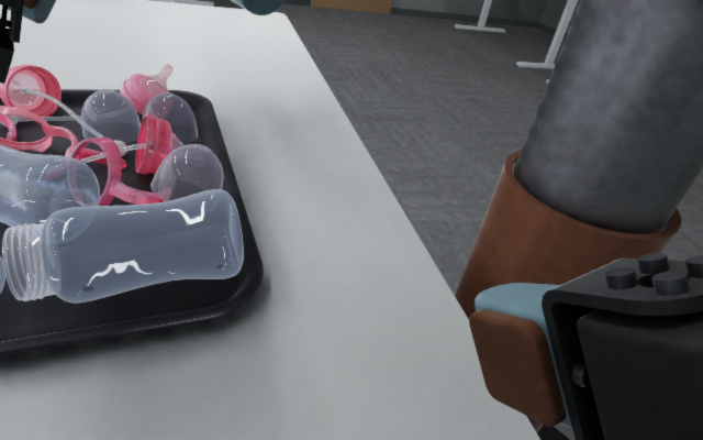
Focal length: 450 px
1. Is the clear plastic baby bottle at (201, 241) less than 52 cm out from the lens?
Yep
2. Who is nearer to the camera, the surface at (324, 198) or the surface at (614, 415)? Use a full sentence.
Out of the surface at (324, 198) and the surface at (614, 415), closest to the camera is the surface at (614, 415).
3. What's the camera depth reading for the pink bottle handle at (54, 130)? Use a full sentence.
In this image, the depth of the pink bottle handle at (54, 130) is roughly 45.2 cm.
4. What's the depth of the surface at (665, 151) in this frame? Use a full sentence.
The distance from the camera to the surface at (665, 151) comes out to 32.6 cm.
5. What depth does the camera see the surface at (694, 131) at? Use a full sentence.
The camera is separated from the surface at (694, 131) by 31.8 cm.
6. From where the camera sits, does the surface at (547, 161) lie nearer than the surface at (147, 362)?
Nope
